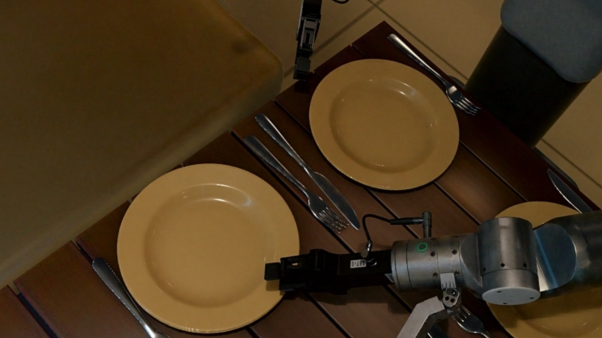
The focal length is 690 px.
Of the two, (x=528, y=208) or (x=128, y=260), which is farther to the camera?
(x=528, y=208)

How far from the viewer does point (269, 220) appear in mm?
917

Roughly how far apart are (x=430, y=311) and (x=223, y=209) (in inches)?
13.11

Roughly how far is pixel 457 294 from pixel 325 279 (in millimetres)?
149

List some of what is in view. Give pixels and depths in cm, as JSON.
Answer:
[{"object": "yellow plate", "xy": [219, 249], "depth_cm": 90.0}, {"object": "silver fork", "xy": [471, 324], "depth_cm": 90.4}]

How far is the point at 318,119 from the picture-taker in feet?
3.29

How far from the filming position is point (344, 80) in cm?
104.5

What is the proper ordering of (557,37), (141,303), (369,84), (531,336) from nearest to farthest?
(141,303)
(531,336)
(557,37)
(369,84)

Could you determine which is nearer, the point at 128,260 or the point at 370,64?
the point at 128,260

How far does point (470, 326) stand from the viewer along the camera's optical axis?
902 mm

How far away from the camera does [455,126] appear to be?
1028 mm

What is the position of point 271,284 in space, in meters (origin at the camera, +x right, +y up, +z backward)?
(-0.036, -0.144, -0.873)

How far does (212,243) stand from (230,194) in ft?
0.24

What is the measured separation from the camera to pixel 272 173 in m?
0.98

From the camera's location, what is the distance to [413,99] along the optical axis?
1060mm

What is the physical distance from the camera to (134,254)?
866mm

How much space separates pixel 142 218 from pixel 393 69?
0.44m

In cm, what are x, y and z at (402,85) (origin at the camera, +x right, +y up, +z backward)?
(15.6, 13.0, -106.2)
